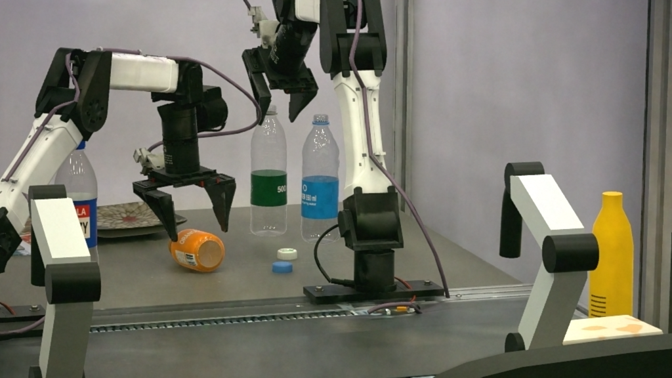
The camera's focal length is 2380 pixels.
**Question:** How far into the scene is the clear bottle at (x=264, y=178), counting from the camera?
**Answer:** 4.06 m.

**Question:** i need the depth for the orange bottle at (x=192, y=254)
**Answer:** 3.79 m.

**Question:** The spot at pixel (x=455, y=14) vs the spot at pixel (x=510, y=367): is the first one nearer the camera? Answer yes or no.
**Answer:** No.

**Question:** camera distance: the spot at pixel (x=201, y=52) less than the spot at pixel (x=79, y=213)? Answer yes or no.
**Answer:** No.

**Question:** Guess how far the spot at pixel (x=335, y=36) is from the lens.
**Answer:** 3.65 m.

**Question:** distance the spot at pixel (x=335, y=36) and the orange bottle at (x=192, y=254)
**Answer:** 0.43 m.

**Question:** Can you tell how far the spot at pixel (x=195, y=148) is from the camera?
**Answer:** 3.80 m.

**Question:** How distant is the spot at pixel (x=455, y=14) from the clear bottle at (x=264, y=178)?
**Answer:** 0.45 m.

